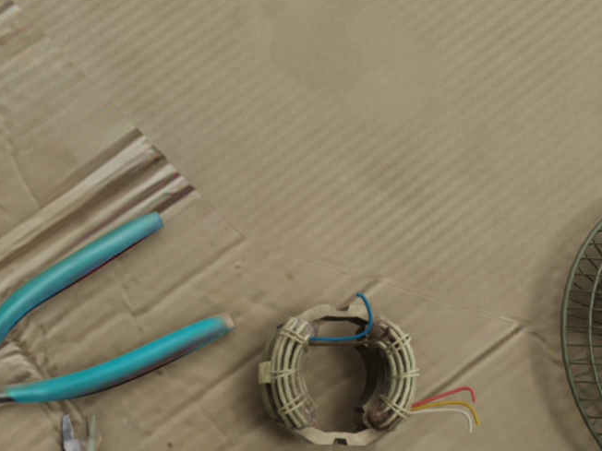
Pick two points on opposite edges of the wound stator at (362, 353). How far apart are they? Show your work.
Physical span ≈ 8.5 cm
Edges: (356, 305), (373, 439)
Span in pixels = sqrt((373 - 356)^2 + (439 - 305)^2) = 135 px
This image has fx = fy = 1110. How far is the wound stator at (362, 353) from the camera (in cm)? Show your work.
Depth = focal length * physical span / span in pixels = 1110 * 8.5 / 135 = 69.9 cm
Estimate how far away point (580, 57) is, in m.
0.80
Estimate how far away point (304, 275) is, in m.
0.76
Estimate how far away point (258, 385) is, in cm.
74.1
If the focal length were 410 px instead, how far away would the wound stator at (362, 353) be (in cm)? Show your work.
Depth = focal length * physical span / span in pixels = 410 * 8.5 / 135 = 25.8 cm
